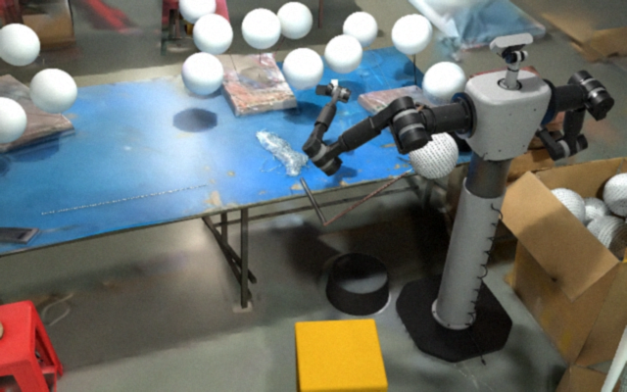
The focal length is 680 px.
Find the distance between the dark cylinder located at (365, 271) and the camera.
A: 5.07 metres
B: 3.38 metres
B
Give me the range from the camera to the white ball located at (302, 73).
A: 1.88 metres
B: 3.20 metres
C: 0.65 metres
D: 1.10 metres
B
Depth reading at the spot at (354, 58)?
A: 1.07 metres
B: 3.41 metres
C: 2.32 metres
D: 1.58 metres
B
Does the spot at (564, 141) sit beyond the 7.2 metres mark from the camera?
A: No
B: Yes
A
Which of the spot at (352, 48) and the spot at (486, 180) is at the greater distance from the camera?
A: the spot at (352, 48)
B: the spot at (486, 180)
A
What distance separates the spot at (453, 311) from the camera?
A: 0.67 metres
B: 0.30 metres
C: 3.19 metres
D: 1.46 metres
C
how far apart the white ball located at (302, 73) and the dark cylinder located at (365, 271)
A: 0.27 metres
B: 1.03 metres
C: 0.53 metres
B
